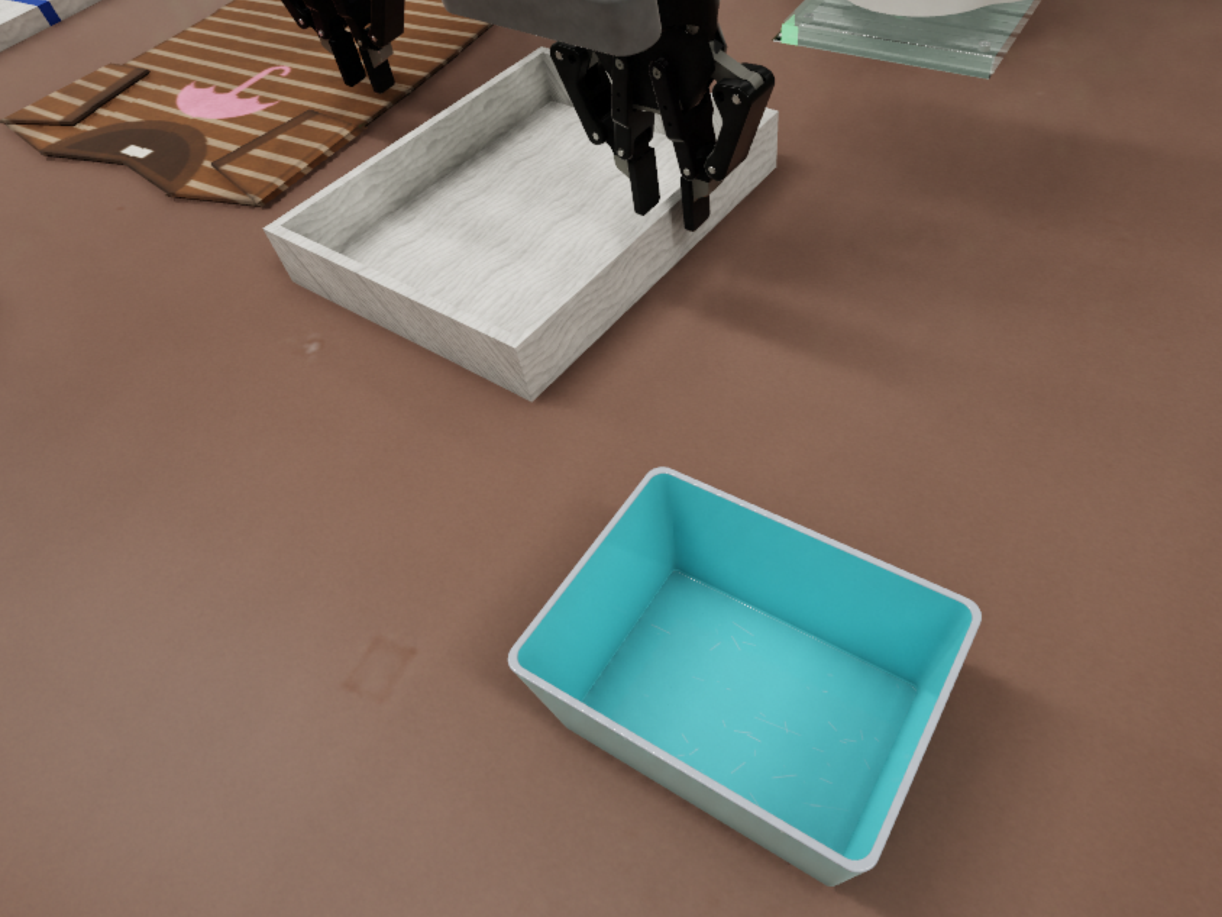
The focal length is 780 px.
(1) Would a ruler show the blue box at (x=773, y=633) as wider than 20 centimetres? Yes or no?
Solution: no
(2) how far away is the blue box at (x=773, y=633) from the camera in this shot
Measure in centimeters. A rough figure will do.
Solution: 36 centimetres
